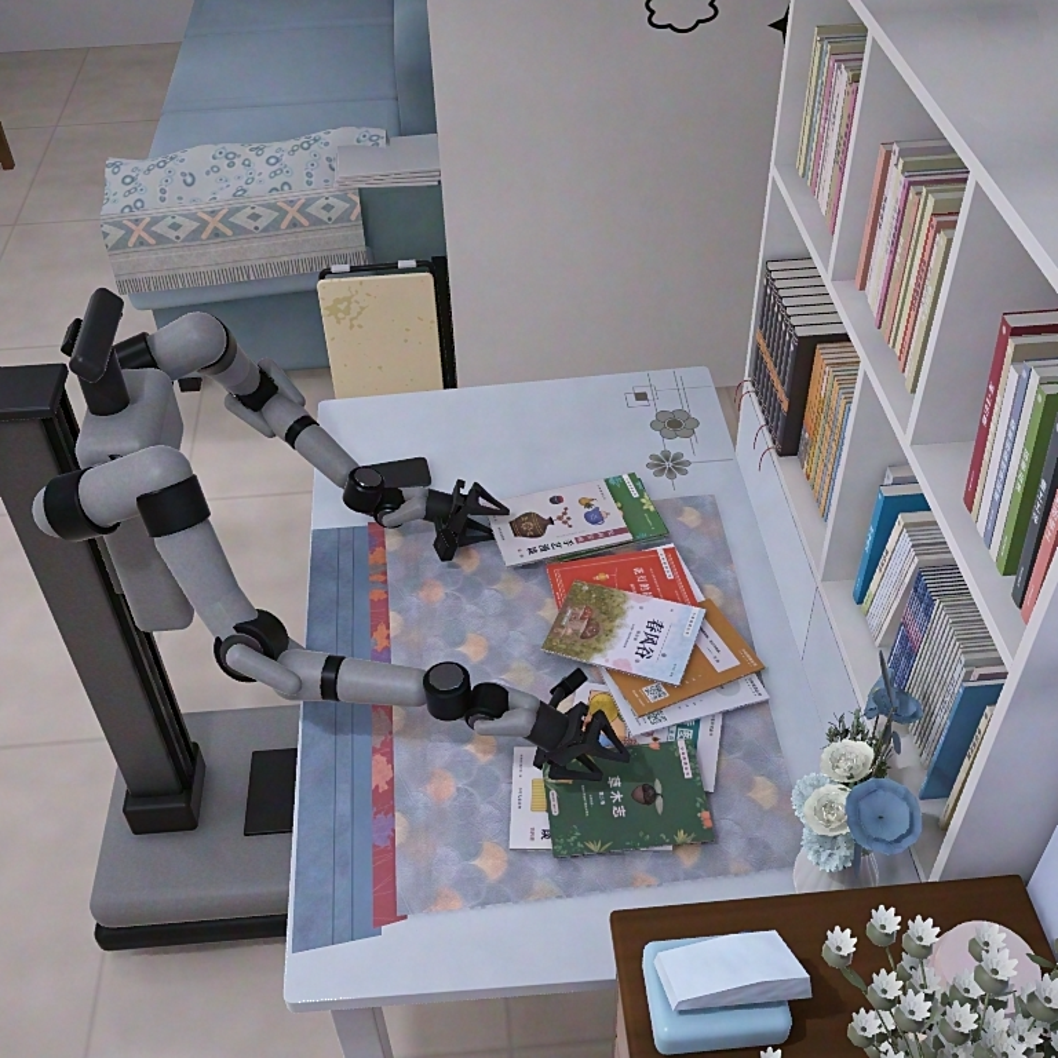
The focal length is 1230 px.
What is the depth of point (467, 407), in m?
2.472
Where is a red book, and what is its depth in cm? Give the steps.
Location: (645, 569)
Edge pixels: (549, 581), (685, 577)
Apparent size = √((685 − 549)² + (581 − 577)²) = 136 px
Physical size ≈ 23.2 cm
Depth = focal length × physical size / apparent size = 1230 × 23.2 / 136 = 209.8 cm
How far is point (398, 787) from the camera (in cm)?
181.8
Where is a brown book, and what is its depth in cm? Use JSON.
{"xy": [718, 655], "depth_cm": 196.3}
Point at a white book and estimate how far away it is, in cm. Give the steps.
Location: (590, 515)
Edge pixels: (494, 535), (618, 509)
Apparent size = √((618 − 494)² + (535 − 509)²) = 127 px
Physical size ≈ 22.9 cm
Depth = focal length × physical size / apparent size = 1230 × 22.9 / 127 = 221.8 cm
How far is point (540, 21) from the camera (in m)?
2.902
